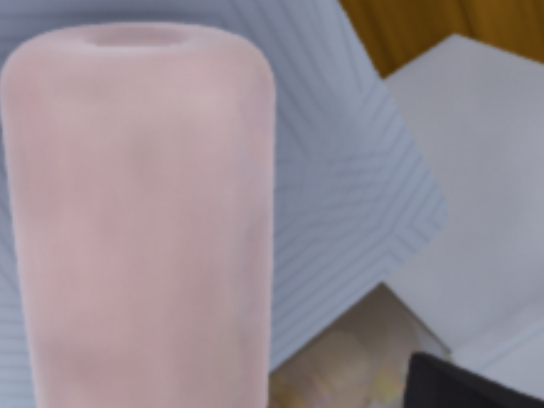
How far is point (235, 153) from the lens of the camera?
0.144 metres

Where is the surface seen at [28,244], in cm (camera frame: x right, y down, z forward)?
(-5.4, 0.9, 15.0)

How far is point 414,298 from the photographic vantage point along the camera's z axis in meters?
0.664

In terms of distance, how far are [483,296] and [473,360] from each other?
4.01 inches

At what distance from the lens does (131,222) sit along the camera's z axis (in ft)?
0.453

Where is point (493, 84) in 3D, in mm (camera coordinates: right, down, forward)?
(262, -138, 895)

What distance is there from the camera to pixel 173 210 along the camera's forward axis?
13.9 cm

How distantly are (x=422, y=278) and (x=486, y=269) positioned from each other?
0.059 meters

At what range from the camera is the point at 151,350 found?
149mm

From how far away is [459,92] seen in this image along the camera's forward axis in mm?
917

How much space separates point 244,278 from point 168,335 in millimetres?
22

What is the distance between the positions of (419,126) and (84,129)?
796 mm

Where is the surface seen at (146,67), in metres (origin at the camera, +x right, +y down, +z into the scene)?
(-0.024, -0.025, 0.134)

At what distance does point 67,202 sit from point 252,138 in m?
0.040

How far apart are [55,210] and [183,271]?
1.14 inches

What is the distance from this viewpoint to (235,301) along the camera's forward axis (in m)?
0.156

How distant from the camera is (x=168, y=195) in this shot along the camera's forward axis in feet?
0.452

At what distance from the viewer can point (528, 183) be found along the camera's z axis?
0.726 m
